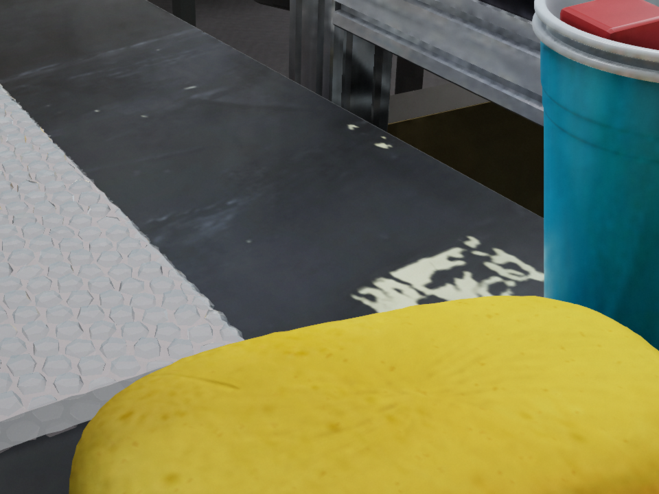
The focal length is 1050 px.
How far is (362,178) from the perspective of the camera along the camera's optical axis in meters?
0.501

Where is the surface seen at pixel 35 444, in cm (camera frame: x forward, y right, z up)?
(33.0, -9.3, -6.2)

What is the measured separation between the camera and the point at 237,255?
17.10 inches

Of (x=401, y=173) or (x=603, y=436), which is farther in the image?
(x=401, y=173)

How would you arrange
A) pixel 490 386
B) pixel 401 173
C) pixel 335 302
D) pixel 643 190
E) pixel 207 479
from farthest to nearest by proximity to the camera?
pixel 401 173
pixel 335 302
pixel 643 190
pixel 490 386
pixel 207 479

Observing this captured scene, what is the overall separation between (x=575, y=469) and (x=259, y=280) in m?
0.220

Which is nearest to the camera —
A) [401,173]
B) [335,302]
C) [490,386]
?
[490,386]

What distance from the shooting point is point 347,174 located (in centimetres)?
50.4

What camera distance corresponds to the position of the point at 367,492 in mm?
204

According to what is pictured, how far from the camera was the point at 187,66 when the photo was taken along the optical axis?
623 mm

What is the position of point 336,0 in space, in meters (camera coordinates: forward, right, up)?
(0.635, 0.004, 0.150)

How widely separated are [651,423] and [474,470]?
0.044 metres

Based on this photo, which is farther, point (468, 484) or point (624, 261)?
point (624, 261)

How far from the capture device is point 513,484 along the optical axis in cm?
21.1

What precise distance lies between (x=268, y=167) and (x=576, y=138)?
212mm

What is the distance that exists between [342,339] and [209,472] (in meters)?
0.051

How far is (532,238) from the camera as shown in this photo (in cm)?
45.5

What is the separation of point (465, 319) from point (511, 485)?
53mm

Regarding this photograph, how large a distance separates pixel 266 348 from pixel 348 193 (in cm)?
25.3

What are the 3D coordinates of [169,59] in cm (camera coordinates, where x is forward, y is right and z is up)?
(63.2, -9.7, 11.3)

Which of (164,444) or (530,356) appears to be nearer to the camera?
(164,444)

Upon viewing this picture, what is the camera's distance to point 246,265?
1.403 feet

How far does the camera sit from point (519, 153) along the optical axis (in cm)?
87.4
